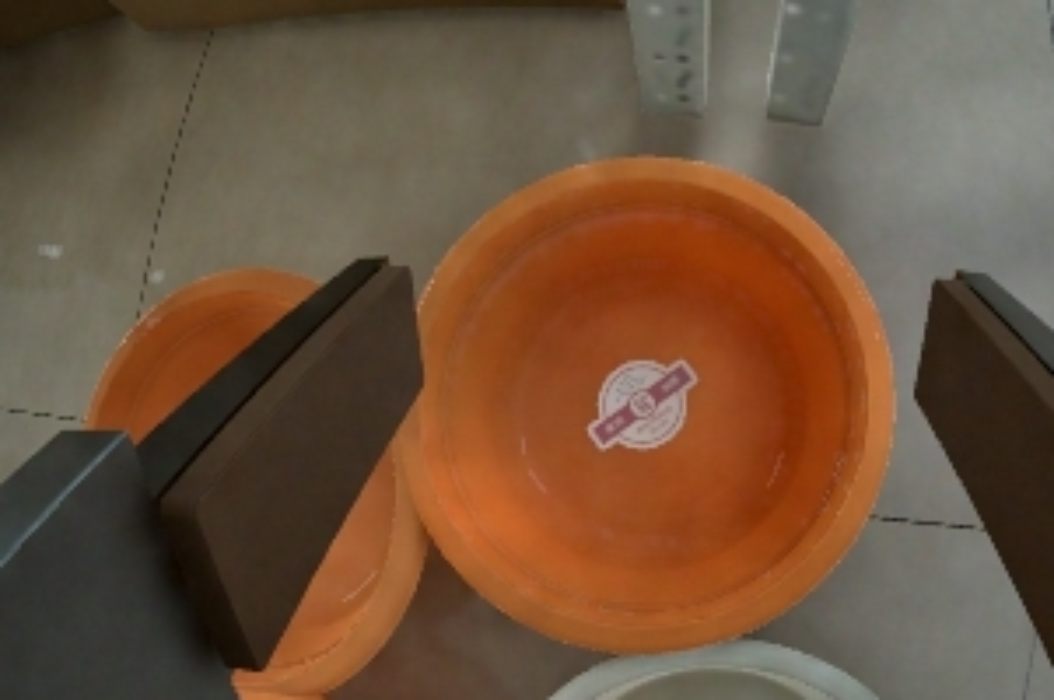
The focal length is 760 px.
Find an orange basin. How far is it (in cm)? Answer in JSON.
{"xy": [677, 463], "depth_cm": 55.0}
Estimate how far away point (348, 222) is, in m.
0.578
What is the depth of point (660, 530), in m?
0.548
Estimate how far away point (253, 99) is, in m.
0.590
